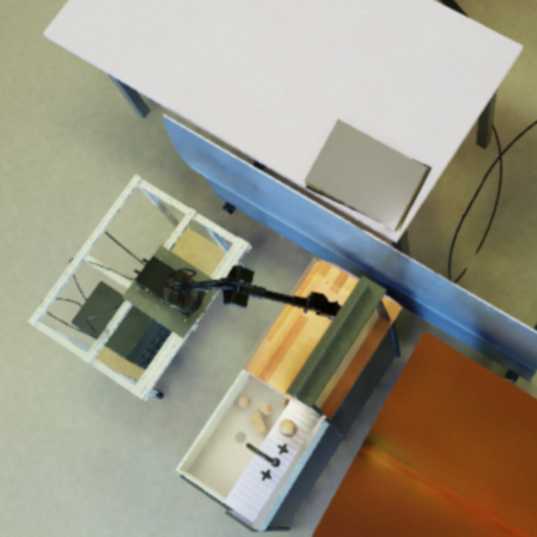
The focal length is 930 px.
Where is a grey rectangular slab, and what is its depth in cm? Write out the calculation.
Location: (359, 167)
Edge pixels: (319, 151), (414, 201)
Span in pixels = √((414 - 319)² + (201 - 151)²) = 107 px
Real span ≈ 31.2 cm
Distance from the camera = focal length · real span / span in pixels = 930 · 31.2 / 107 = 271.2 cm
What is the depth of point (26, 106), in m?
3.612
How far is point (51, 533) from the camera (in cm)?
314.6
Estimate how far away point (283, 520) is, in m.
2.898
